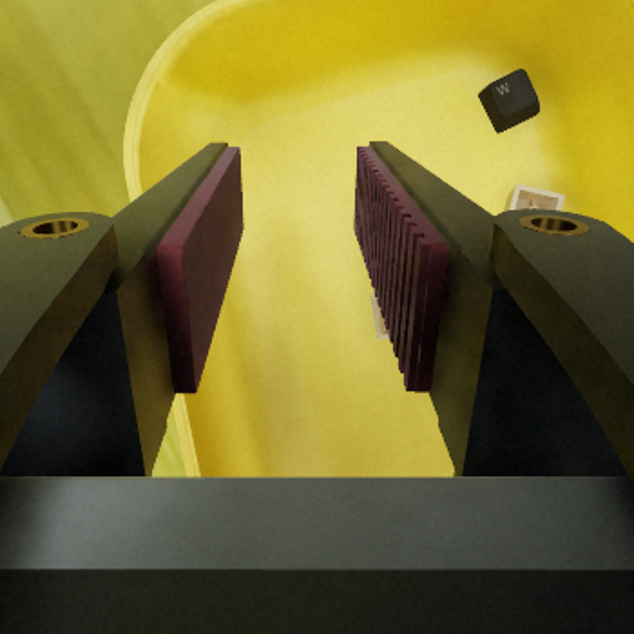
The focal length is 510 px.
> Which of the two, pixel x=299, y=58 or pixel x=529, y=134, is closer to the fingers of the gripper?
pixel x=299, y=58
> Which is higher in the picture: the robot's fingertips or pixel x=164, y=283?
the robot's fingertips
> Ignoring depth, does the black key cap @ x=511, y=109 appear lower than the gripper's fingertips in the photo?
no
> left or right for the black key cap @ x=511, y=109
right
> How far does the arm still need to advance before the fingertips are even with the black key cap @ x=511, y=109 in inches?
about 2.9 inches
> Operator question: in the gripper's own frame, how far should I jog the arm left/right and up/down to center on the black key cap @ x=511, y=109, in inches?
right by 3.1 inches and up by 0.5 inches
